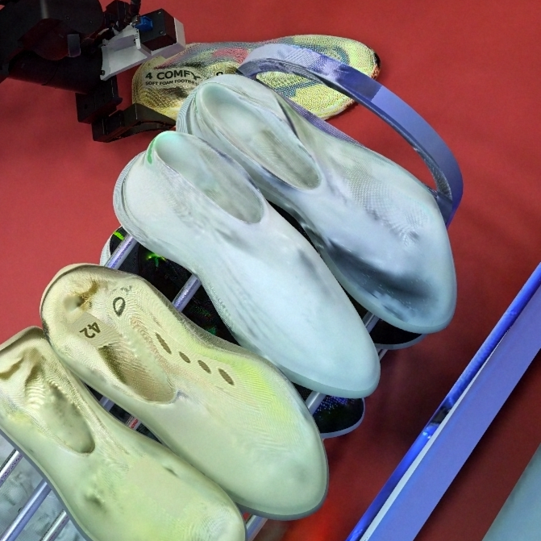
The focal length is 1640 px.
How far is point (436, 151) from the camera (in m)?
1.271
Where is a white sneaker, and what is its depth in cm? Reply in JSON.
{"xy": [222, 251], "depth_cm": 128.7}
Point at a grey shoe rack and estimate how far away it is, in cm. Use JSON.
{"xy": [300, 65], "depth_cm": 127.8}
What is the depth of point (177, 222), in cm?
129.4
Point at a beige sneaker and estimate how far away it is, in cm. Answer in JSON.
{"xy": [166, 511], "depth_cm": 124.4}
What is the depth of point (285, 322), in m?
1.283
